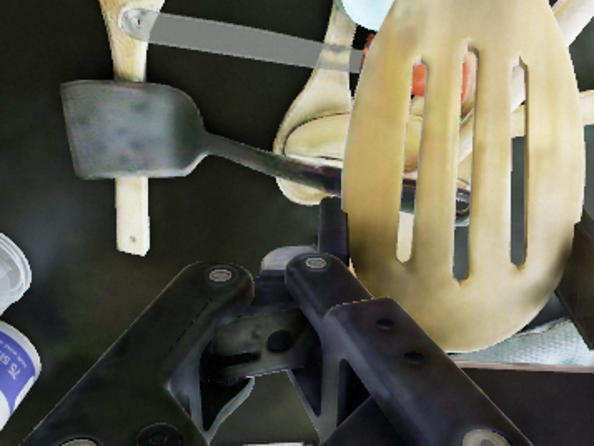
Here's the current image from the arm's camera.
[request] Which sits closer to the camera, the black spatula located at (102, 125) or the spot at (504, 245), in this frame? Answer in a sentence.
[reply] The black spatula located at (102, 125) and the spot at (504, 245) differ in depth, and the closer of them is the spot at (504, 245).
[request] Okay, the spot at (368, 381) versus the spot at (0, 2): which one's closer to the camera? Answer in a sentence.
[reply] Looking at the spot at (368, 381) and the spot at (0, 2), the camera sits closer to the spot at (368, 381).
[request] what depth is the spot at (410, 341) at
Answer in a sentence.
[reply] In this image, the depth of the spot at (410, 341) is roughly 3.5 inches.
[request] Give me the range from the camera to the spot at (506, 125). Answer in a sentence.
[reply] The spot at (506, 125) sits 5.6 inches from the camera.
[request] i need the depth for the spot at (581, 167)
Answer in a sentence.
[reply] The spot at (581, 167) sits 5.8 inches from the camera.
